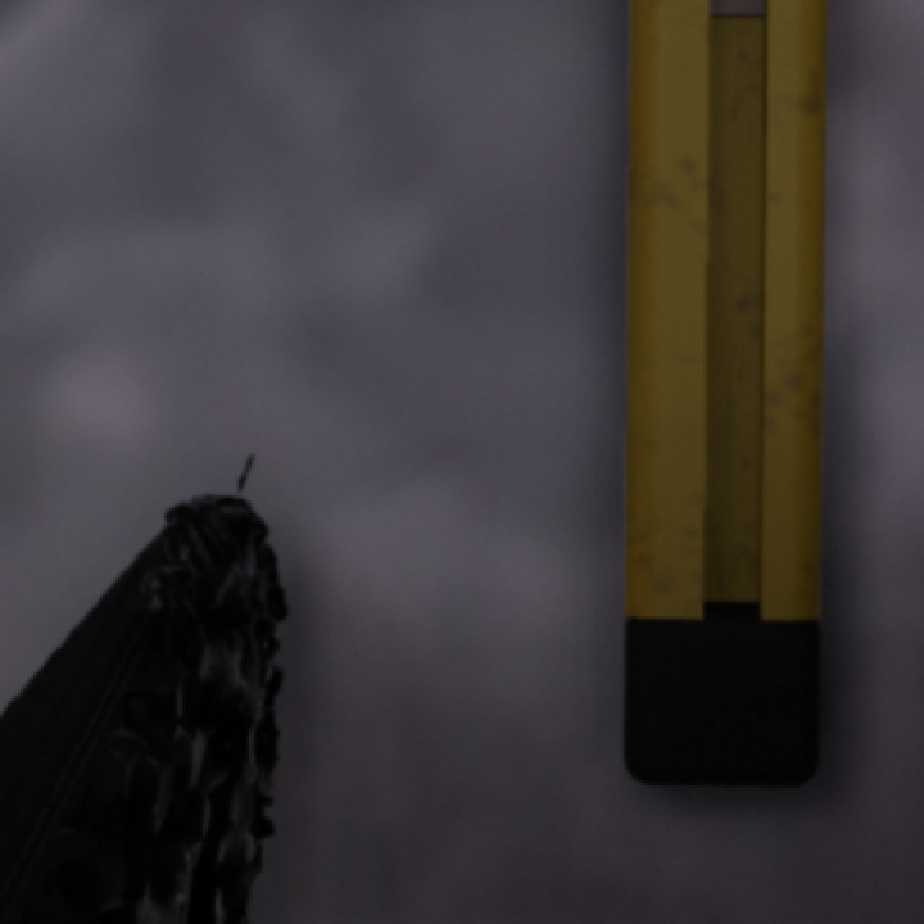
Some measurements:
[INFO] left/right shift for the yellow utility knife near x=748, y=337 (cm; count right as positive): +0.9
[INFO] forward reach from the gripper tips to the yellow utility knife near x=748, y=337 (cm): 1.7
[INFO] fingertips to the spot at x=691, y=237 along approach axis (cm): 2.0
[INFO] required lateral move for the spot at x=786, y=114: right
